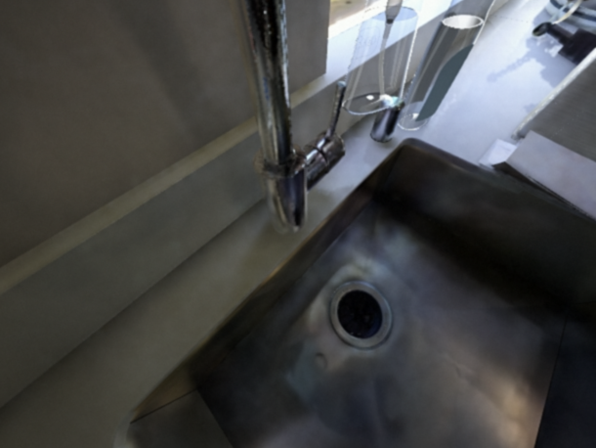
Query: The dish soap bottle at [415, 114] and the clear bottle at [379, 34]: which one is nearer to the camera?
Result: clear bottle
Query: Depth to the faucet spout at [267, 29], please. Answer in inches. Digits only.
Result: 4.0
Query: Which is nearer in depth, the spot at pixel [33, 218] or the spot at pixel [564, 183]?
Result: spot at pixel [33, 218]
Query: how far away is the spot at pixel [318, 215] from the camera in this shot
Answer in inches. Digits only.
Result: 11.1
Query: Looking at this photo, is the spot at pixel [156, 433] farther from the camera than the spot at pixel [127, 5]? Yes or no?
Result: Yes
Query: Please tell me the depth of the spot at pixel [150, 281] as seen from the camera. Answer in inches. Digits only.
Result: 9.3
